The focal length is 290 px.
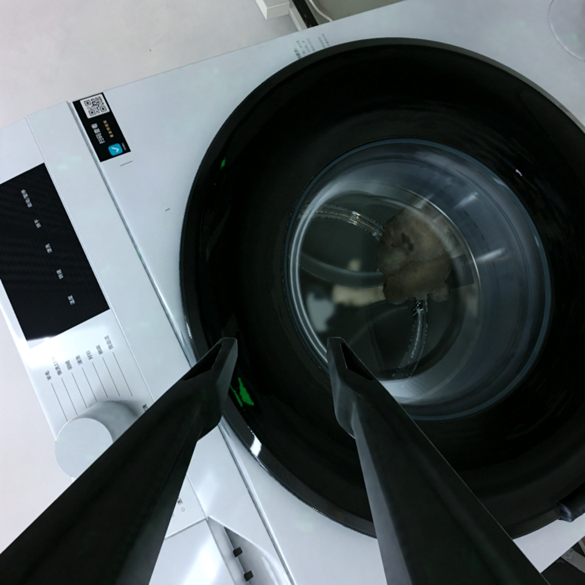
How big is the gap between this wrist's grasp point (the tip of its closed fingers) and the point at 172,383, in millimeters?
194

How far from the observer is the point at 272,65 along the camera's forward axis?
307 mm

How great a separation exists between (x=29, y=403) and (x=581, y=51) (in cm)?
120.6

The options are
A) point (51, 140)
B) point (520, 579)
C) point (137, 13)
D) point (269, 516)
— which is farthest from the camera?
point (137, 13)

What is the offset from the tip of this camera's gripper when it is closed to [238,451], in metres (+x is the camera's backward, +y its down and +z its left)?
(-0.152, 0.117, 0.043)

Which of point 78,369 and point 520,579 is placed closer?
point 520,579

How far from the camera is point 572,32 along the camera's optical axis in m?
0.38

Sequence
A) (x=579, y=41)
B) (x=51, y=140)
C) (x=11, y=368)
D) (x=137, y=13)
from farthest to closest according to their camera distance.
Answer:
1. (x=137, y=13)
2. (x=11, y=368)
3. (x=579, y=41)
4. (x=51, y=140)

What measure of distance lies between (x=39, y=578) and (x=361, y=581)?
31.4 centimetres

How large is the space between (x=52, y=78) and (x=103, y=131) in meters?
0.88

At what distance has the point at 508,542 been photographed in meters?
0.04

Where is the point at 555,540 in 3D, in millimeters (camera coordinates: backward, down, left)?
(-272, 233, -247)

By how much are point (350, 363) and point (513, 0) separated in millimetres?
561

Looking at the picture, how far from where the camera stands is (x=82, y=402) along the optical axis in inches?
9.86

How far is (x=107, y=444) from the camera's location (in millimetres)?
219

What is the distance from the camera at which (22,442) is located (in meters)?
0.68

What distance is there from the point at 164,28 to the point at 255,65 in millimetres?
918

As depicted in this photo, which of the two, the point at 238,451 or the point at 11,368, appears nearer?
the point at 238,451

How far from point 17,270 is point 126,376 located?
0.14 meters

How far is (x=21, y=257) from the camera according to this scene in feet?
0.86

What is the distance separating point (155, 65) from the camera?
0.88m

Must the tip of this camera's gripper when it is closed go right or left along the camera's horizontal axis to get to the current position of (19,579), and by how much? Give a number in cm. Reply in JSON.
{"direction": "left", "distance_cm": 2.7}

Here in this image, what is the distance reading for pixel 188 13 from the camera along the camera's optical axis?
0.93 m

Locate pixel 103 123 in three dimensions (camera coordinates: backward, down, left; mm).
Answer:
(-275, -161, 179)

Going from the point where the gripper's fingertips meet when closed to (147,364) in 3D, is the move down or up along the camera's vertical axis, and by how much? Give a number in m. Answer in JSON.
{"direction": "down", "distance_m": 0.042}

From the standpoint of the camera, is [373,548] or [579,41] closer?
[373,548]

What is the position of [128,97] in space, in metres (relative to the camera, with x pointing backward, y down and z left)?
(-0.281, -0.190, 0.160)
